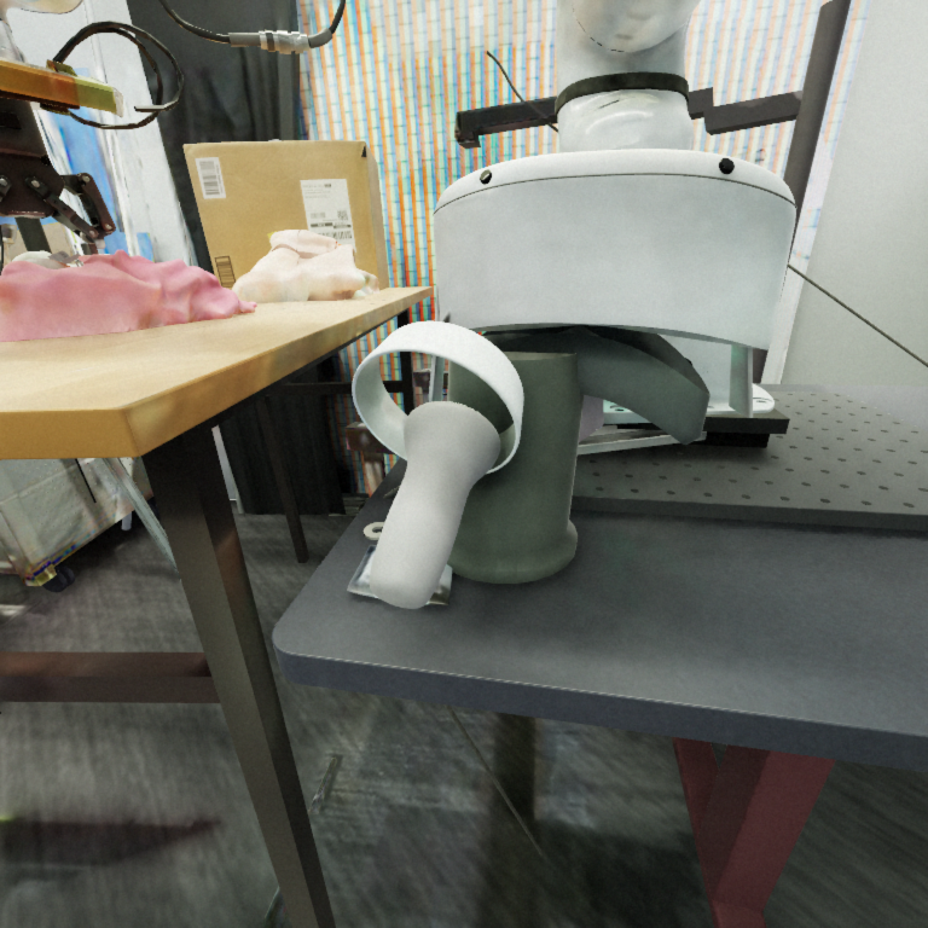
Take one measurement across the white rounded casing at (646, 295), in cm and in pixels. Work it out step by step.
Physical size ≈ 16.3 cm
Opposite edges: (436, 291), (780, 299)
Size in the image = √((780 - 436)² + (299 - 291)²) = 344 px
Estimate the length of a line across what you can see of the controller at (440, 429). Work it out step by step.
Physical size ≈ 9.8 cm
Opposite edges: (431, 321), (451, 550)
Size in the image = √((451 - 431)² + (550 - 321)²) = 230 px
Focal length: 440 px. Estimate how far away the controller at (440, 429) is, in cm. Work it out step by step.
Depth = focal length · physical size / size in the image = 440 · 9.8 / 230 = 18.7 cm
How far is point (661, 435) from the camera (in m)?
0.404
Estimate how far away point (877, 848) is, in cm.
75.6
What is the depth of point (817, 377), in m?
1.510
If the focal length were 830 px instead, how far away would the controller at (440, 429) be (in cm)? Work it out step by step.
Depth = focal length · physical size / size in the image = 830 · 9.8 / 230 = 35.4 cm
